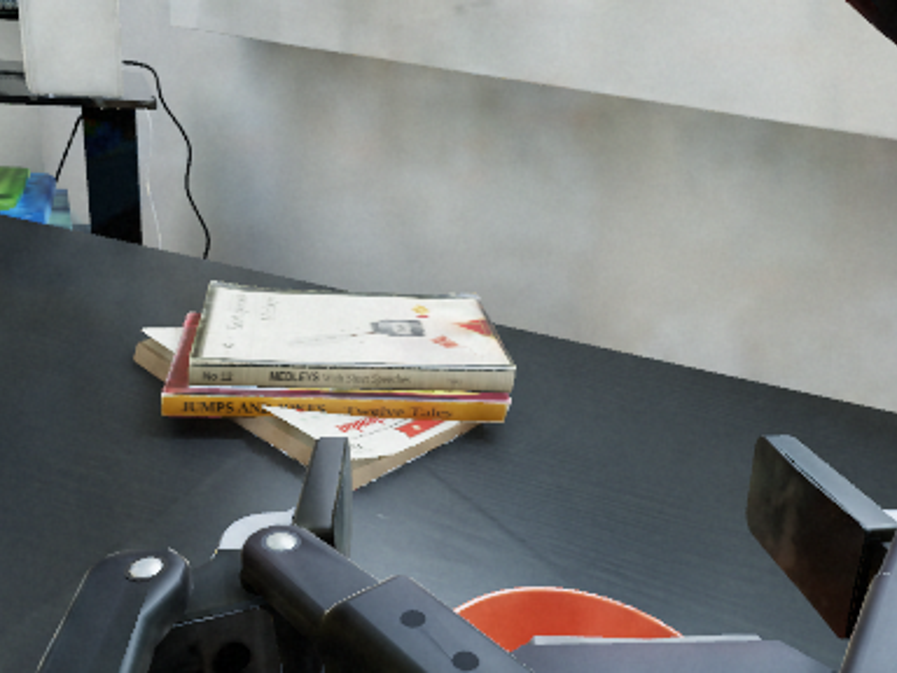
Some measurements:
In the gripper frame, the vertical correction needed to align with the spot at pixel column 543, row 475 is 11 cm down.
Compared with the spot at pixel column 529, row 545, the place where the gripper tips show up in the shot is higher.
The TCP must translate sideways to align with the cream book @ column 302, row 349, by 8 cm to the left.
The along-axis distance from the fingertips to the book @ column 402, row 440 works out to 20 cm.
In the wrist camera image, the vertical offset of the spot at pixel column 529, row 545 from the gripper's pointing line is 11 cm down.
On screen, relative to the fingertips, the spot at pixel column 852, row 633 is lower.
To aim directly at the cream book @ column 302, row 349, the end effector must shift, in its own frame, down.
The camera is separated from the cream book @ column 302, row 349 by 42 cm.
